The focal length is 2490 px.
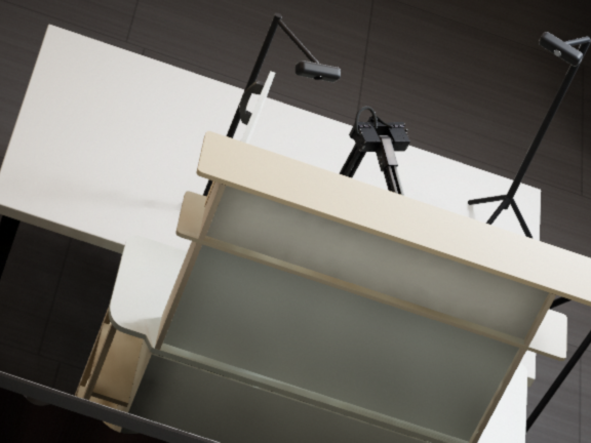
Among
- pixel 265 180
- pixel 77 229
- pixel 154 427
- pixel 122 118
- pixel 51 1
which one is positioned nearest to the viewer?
pixel 154 427

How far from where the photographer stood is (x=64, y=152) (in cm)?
494.4

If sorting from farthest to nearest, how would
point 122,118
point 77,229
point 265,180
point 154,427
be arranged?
point 122,118, point 77,229, point 265,180, point 154,427

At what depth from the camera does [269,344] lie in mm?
4401

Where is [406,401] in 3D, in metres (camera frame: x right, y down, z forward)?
(0.199, 0.322, 4.449)

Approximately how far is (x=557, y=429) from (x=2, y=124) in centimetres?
143.2

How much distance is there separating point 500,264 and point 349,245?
259 millimetres

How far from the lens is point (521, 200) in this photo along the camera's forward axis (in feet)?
17.518

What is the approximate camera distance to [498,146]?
6.274 metres

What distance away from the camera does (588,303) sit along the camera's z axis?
4.252m

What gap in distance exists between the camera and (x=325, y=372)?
174.32 inches

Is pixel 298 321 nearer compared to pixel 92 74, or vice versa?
pixel 298 321

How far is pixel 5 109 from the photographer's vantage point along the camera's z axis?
572.2cm

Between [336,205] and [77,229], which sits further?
[77,229]

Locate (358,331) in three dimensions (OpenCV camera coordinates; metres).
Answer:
(0.111, 0.194, 4.364)

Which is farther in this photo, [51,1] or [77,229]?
[51,1]

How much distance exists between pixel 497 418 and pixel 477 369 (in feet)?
0.701

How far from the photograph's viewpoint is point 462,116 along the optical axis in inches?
248.94

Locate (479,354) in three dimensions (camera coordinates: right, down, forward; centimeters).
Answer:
(32.3, 23.3, 436.5)

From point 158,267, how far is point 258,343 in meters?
0.289

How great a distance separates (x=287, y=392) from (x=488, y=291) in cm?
42.4

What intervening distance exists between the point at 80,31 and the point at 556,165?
125.0cm

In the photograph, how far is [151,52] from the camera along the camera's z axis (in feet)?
19.966
